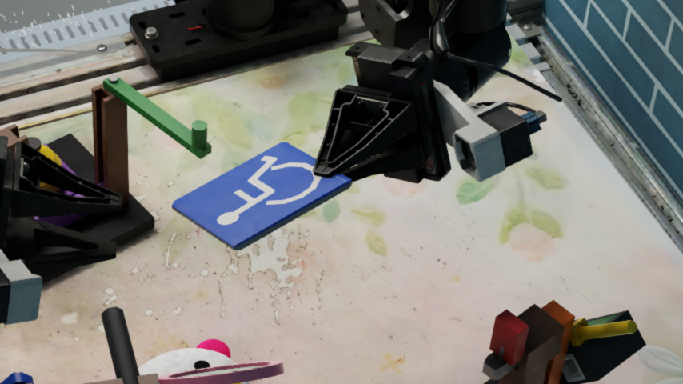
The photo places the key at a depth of 1.41 meters.
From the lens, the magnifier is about 1.42 meters away.
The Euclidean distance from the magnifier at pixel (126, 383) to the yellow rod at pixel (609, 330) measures 0.35 meters.
